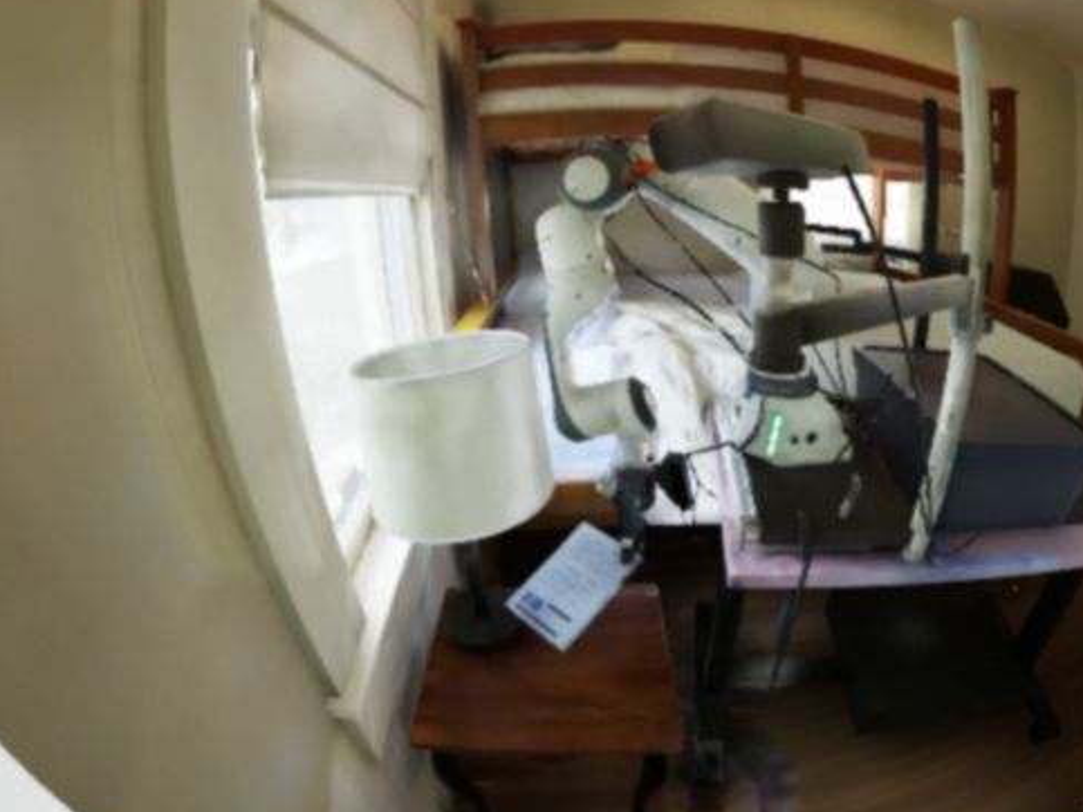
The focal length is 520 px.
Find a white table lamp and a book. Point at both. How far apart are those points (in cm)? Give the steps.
White table lamp: at (469, 460), depth ≈ 62.6 cm
Book: at (563, 606), depth ≈ 78.1 cm
Offset across the image ≈ 26.2 cm
Depth offset = 78.1 − 62.6 = 15.5 cm
Straight-line distance = √(offset across the image² + depth offset²) = √(26.2² + 15.5²) = 30.4 cm
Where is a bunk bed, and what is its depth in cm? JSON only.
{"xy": [523, 126], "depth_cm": 138.7}
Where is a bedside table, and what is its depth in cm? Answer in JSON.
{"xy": [613, 689], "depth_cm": 76.0}
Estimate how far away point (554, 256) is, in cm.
81.5
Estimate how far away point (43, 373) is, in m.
0.206
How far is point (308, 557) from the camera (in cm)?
52.9
